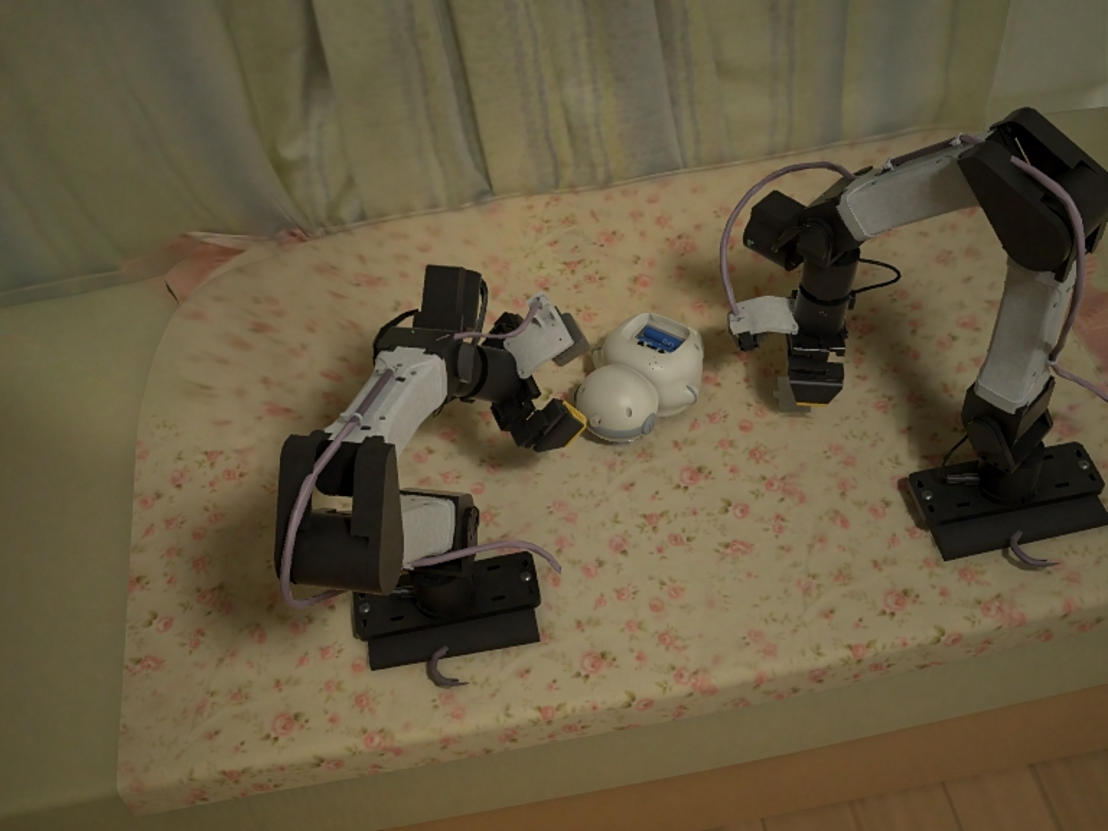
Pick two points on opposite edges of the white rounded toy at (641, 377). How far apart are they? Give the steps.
Real size ~ 11.9 cm
Opposite edges: (611, 333), (667, 416)
Apparent size = sqrt((667 - 611)**2 + (416 - 333)**2) = 100 px
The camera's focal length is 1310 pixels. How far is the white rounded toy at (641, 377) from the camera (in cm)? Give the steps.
Distance = focal length * real size / apparent size = 1310 * 11.9 / 100 = 155.9 cm
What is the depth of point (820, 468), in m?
1.508
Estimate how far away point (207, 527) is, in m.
1.515
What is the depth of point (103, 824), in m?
1.351
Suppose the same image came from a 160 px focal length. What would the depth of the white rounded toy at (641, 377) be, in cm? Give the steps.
Distance = focal length * real size / apparent size = 160 * 11.9 / 100 = 19.0 cm
